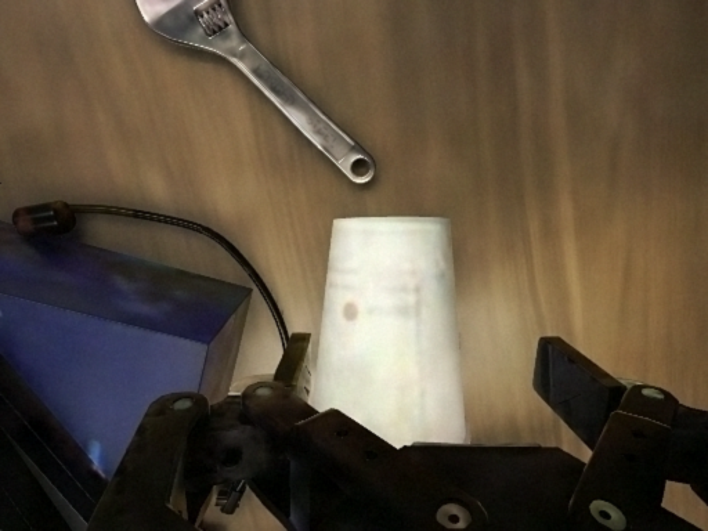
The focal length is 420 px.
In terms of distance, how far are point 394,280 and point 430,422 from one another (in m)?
0.064

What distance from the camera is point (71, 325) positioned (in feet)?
0.561

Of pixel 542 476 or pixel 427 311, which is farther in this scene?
pixel 427 311

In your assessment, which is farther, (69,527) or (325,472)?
(69,527)

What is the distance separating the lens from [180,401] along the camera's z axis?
10.4 cm

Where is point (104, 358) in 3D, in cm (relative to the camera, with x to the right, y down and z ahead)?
(-10.3, 3.8, 17.5)

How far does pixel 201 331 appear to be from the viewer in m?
0.183

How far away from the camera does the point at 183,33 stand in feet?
0.700

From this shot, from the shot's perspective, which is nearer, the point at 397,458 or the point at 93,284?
the point at 397,458

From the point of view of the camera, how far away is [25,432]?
0.166 metres

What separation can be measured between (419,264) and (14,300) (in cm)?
16.5

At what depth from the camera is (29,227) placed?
0.742 feet

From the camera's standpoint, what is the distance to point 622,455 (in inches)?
3.23

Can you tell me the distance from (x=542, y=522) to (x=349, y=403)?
12.2 centimetres

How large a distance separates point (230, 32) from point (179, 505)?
0.699 ft

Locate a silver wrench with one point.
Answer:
(285, 93)

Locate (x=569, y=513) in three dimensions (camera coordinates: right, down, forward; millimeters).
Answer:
(36, 41, 71)

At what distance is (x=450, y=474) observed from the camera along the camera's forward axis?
8.5 cm

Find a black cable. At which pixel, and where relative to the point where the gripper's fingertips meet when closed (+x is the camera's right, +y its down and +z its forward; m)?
(42,215), offset (-0.191, -0.057, 0.055)
